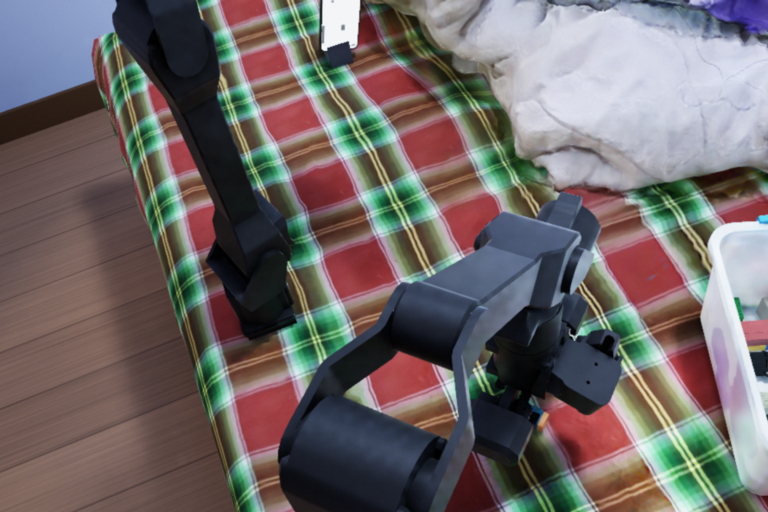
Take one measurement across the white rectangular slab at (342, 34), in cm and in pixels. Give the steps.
True span ≈ 6.2 cm
Opposite edges: (318, 34), (358, 34)
Span in the image = 358 − 318 = 40 px
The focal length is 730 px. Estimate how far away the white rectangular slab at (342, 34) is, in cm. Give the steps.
Depth = focal length × true span / span in the image = 730 × 6.2 / 40 = 113.2 cm
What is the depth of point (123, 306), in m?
1.562
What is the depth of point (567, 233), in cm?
52.8
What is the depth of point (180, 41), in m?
0.557
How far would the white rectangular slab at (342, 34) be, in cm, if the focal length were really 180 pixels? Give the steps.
Depth = focal length × true span / span in the image = 180 × 6.2 / 40 = 27.9 cm
